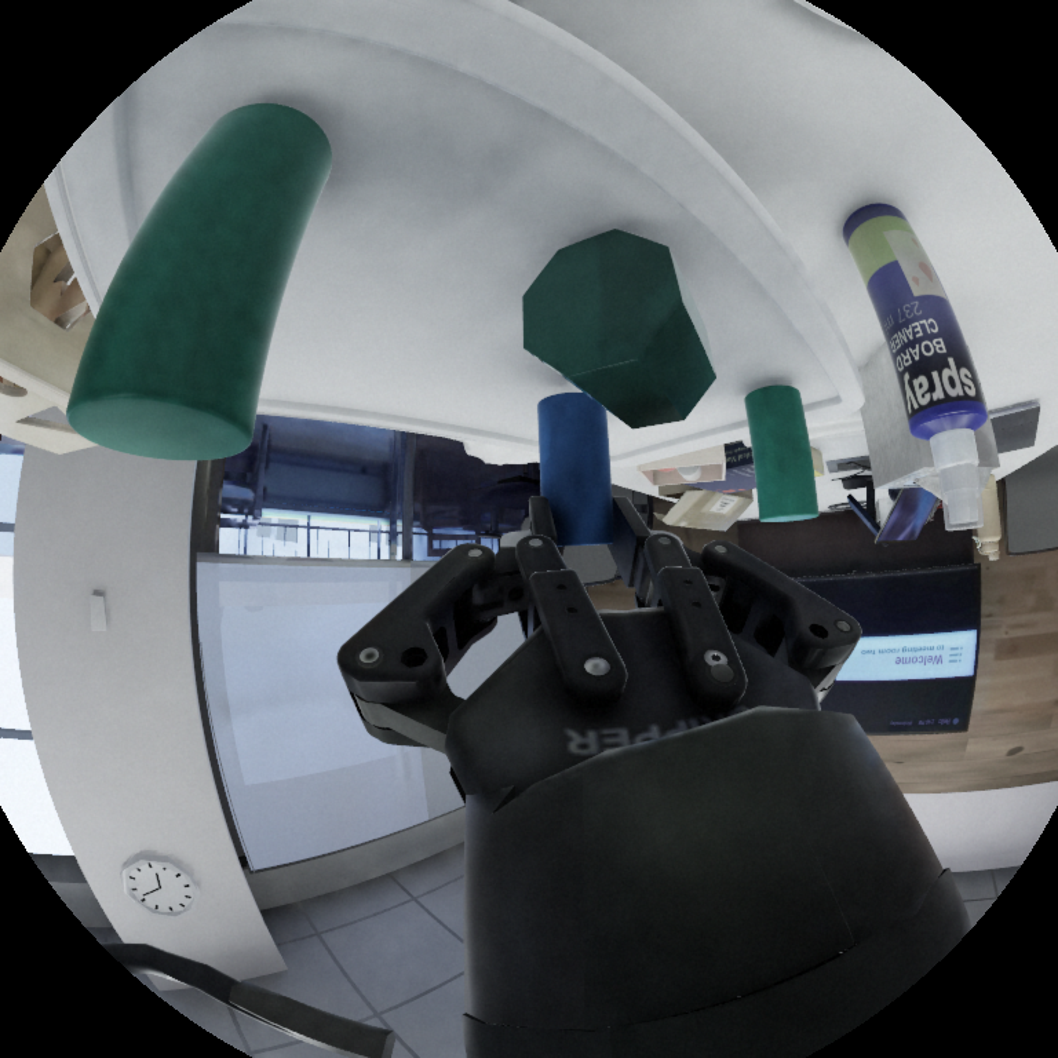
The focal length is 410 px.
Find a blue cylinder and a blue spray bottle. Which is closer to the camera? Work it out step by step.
Blue cylinder: pixel (586, 467), depth ≈ 15.5 cm
Blue spray bottle: pixel (956, 396), depth ≈ 11.0 cm
Compare the depths: 11.0 < 15.5
Closer to the camera: blue spray bottle
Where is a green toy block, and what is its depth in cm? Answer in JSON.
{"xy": [605, 288], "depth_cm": 7.8}
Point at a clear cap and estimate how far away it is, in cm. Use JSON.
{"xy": [959, 504], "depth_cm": 12.0}
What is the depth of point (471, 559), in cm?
11.5
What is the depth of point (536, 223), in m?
0.082
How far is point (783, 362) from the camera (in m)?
0.142
